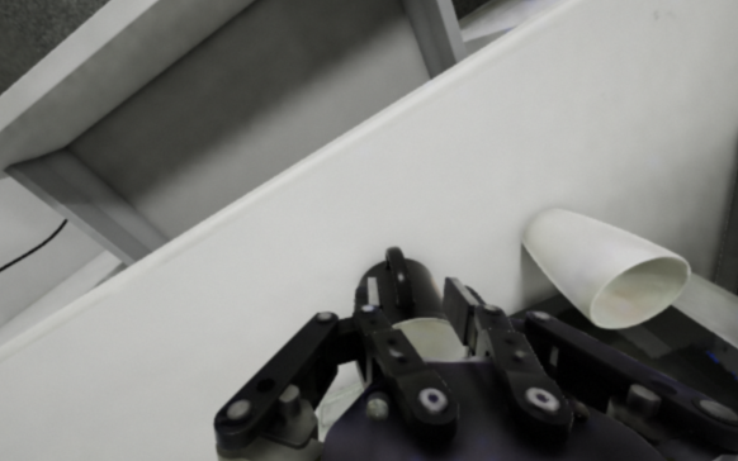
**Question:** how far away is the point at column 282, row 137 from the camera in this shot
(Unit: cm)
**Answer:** 40.1 centimetres

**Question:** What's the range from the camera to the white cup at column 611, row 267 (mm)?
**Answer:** 194 millimetres

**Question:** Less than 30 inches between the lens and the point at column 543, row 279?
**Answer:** yes

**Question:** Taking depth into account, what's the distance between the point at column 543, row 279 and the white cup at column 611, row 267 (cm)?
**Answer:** 14.1 centimetres

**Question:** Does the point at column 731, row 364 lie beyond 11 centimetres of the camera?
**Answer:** yes

